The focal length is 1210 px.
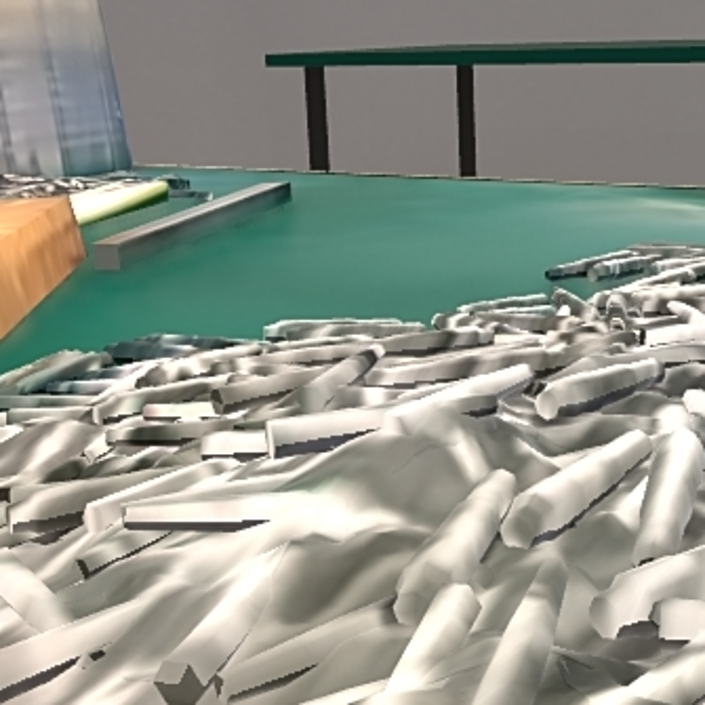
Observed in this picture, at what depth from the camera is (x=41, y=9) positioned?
503 millimetres

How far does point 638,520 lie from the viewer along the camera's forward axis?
0.104 meters

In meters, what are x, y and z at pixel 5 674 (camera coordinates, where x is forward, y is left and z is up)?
(0.093, 0.025, -0.024)

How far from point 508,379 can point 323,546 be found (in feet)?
0.113

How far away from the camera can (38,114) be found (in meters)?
0.503

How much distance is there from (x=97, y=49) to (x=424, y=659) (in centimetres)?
49.0

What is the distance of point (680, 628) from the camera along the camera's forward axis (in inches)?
3.23

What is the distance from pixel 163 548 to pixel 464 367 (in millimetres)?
54

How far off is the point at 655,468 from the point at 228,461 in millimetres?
47

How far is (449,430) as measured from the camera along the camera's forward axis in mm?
116

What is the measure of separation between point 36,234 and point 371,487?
0.201m

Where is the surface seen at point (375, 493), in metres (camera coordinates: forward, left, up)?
(0.108, -0.002, -0.012)

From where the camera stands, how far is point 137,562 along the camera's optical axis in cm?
10.9

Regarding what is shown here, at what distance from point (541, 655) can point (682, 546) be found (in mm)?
30

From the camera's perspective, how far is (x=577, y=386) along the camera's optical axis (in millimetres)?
132

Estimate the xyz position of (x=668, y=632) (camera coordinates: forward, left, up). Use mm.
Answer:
(82, -22, -19)

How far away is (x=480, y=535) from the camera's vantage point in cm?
9.8

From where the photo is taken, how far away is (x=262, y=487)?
0.114 meters
